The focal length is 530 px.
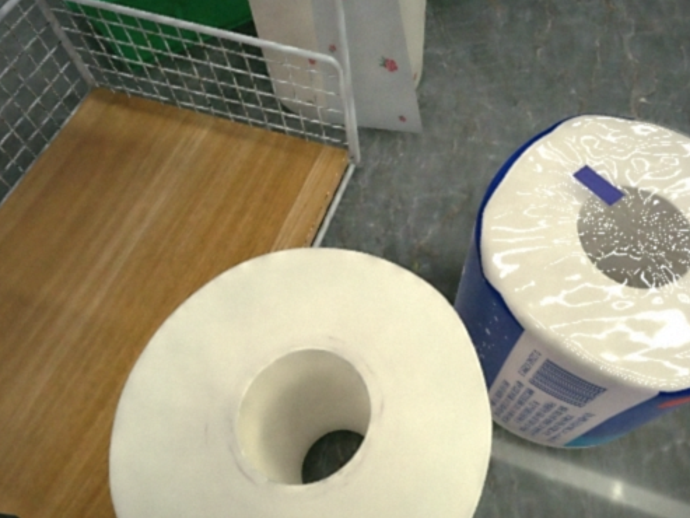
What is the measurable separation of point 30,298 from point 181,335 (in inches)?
7.02

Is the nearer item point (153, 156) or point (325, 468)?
point (325, 468)

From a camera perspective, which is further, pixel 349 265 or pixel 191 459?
pixel 349 265

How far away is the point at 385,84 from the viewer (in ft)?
1.051

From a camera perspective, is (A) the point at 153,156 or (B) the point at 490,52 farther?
(B) the point at 490,52

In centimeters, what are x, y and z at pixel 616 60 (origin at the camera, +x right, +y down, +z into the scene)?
(19.2, -14.0, 37.2)

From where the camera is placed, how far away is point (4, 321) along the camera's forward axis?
0.956 ft

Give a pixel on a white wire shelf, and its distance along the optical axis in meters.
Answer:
(353, 144), 0.323 meters

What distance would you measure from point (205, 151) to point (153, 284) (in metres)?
0.095

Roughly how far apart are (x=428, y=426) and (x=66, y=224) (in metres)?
0.265

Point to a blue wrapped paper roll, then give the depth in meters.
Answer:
[610, 270], 0.170 meters

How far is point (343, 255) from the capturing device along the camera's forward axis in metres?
0.176

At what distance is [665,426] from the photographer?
247mm

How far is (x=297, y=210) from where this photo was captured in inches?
12.29

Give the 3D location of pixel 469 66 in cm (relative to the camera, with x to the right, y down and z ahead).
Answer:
(8.9, -13.7, 38.0)

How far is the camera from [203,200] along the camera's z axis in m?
0.321

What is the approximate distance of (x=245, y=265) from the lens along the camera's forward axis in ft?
0.580

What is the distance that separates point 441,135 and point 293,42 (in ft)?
0.359

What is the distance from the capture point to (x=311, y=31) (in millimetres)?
302
